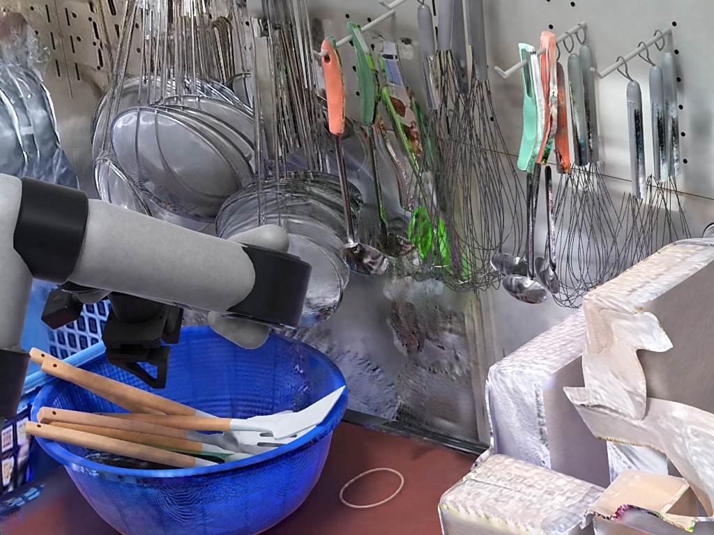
### Please tell me the depth of the solid spatula seen at (308,419) as seen from the camera. In meters, please. A rough figure will do. Just the number.
3.1

### Looking at this photo, what's the depth of the surface at (276,273)? In meters, please. A rough figure will do. Just the number.
2.6

### What's the camera's distance to the mint handled utensil seen at (535,97)? In meters, please. A rough figure will do. Just the number.
2.8

### distance from camera to the wooden handled utensil seen at (90,440)? In meters, please. A rough figure will do. Just the number.
3.0

